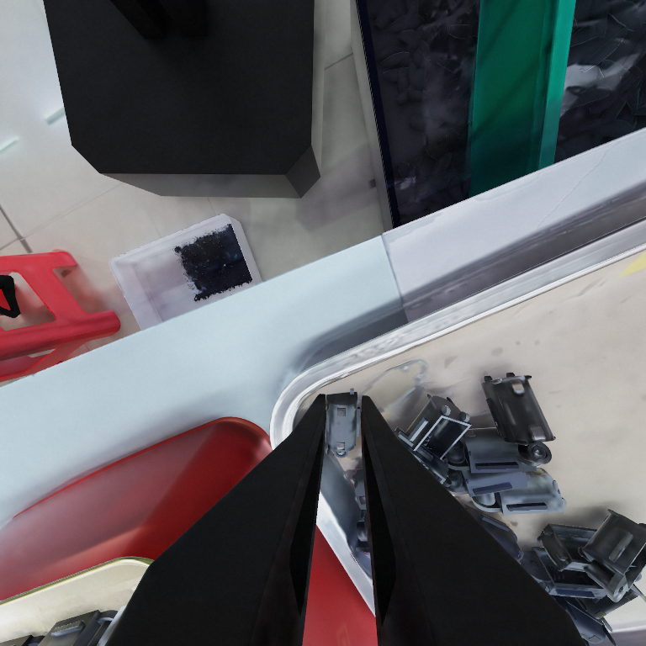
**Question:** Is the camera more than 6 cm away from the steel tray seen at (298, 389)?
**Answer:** yes

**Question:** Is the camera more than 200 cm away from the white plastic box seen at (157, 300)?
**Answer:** no

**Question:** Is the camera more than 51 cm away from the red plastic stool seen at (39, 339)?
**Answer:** yes

